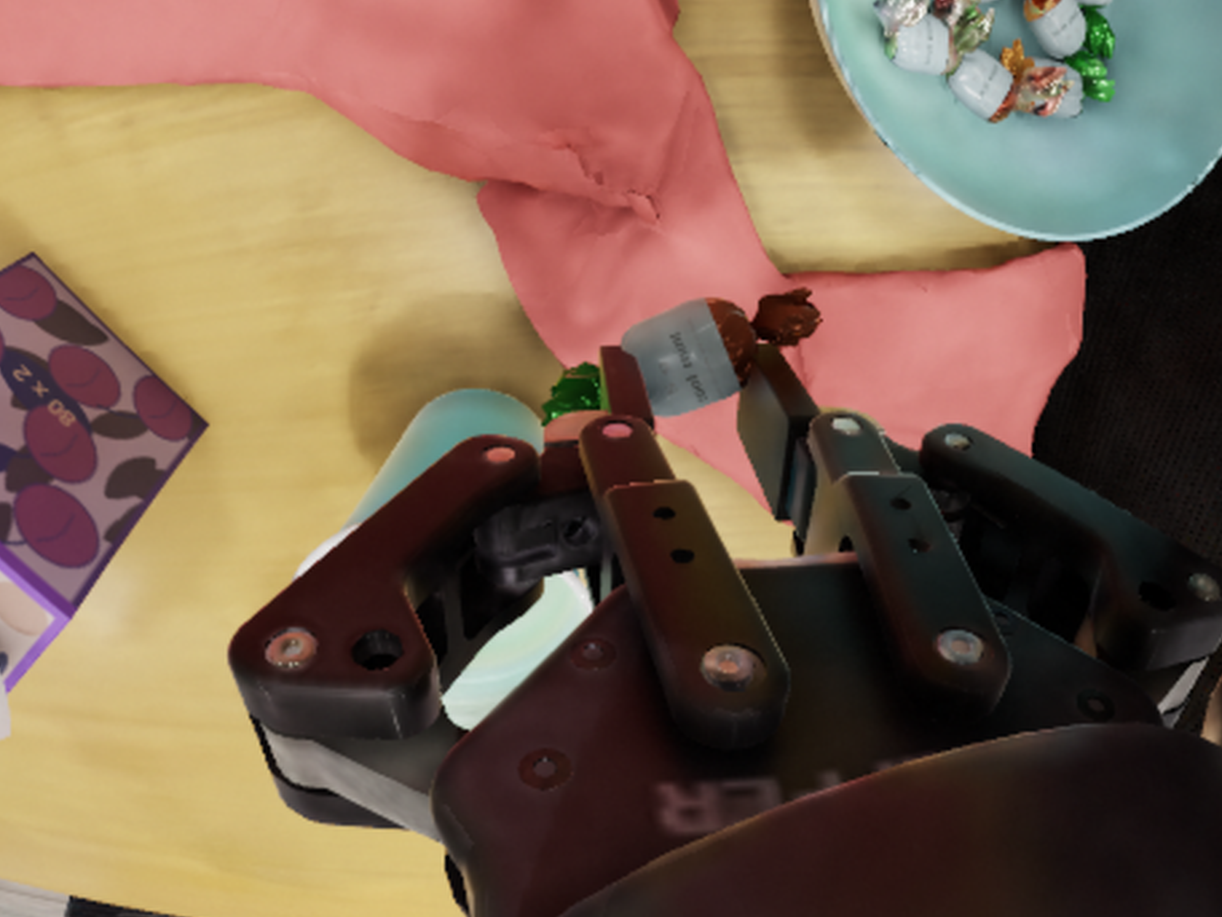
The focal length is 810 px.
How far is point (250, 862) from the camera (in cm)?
51.7
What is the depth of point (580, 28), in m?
0.221
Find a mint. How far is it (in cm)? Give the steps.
Pixel: (682, 352)
Edges: (706, 297), (746, 385)
Apparent size = √((746 - 706)² + (385 - 297)²) = 97 px
Actual size ≈ 2.0 cm
Distance = focal length · actual size / apparent size = 810 · 2.0 / 97 = 16.7 cm
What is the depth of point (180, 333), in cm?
30.7
